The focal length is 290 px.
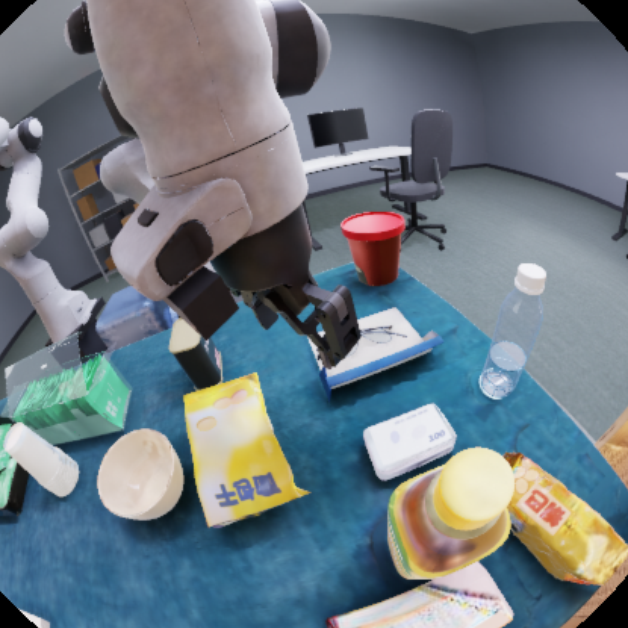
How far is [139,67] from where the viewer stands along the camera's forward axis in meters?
0.069

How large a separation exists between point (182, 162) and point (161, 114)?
0.086 feet

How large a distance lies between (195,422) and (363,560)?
0.229m

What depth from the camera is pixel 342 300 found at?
0.188m

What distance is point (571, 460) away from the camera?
198 mm

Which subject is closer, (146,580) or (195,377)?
(146,580)

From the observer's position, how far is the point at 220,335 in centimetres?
51.6

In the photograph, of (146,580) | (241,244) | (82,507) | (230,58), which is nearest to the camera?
(230,58)

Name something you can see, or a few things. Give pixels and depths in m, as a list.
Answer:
- yellow package [233,427]: 0.277 m
- cream bowl [144,491]: 0.268 m
- clear tea box [61,397]: 0.295 m
- gold snack bag [536,498]: 0.153 m
- small white pack [422,424]: 0.271 m
- black tray [5,421]: 0.365 m

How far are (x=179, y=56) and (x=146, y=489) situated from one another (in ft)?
1.357

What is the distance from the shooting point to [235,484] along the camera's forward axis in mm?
226

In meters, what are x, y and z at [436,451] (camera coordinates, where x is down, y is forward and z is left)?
(0.139, 0.247, -0.125)

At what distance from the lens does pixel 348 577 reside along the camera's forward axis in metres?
0.181

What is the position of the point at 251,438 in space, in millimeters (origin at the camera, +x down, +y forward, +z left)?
(125, 265, 62)

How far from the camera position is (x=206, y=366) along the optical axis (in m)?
0.386

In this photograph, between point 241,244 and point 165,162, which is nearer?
point 165,162

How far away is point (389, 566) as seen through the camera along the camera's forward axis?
0.182 m

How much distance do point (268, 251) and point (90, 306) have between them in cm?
90.3
